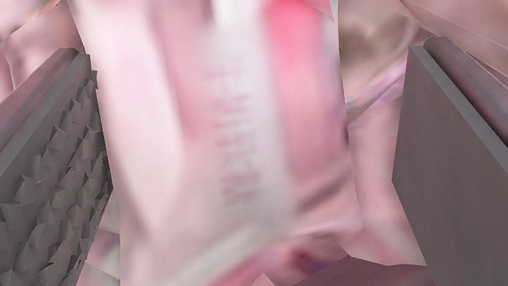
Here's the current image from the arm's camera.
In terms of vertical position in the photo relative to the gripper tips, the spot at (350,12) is further up.
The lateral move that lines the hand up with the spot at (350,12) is 0.7 inches to the right.
